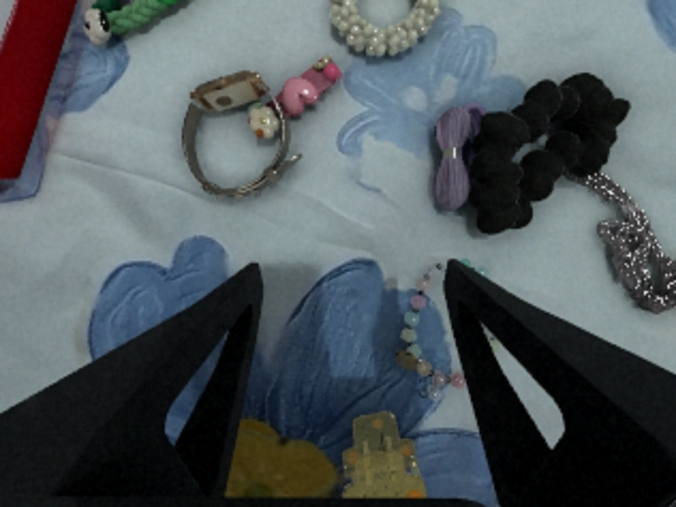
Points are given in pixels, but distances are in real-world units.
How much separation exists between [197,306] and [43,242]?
17.1 cm

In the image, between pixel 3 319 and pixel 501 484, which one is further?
pixel 3 319

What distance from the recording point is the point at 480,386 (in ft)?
0.321

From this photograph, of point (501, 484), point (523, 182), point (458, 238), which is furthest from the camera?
point (458, 238)

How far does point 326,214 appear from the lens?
17.6 centimetres

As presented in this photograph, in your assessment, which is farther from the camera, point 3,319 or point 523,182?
point 3,319

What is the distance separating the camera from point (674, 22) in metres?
0.154

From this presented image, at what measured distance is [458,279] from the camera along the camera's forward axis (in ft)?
0.343

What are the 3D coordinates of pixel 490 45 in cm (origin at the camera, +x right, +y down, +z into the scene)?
(8.6, -12.0, 16.3)

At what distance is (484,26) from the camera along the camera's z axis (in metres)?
0.161

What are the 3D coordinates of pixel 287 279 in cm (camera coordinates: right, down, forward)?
(-2.7, 0.9, 17.5)

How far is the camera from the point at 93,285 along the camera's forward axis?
0.184m

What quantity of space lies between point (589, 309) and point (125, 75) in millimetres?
294

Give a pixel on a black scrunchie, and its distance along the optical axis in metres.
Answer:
(576,101), 0.143 metres

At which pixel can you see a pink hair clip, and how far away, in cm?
(326, 75), 16.3 cm

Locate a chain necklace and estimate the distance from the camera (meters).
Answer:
(647, 244), 0.178 meters

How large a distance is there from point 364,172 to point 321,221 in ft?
0.124

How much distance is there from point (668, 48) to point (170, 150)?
278 millimetres

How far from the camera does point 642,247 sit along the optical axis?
0.583 ft

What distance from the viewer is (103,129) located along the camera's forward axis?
17.2 centimetres

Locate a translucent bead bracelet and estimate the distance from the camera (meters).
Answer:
(422, 366), 0.183 meters
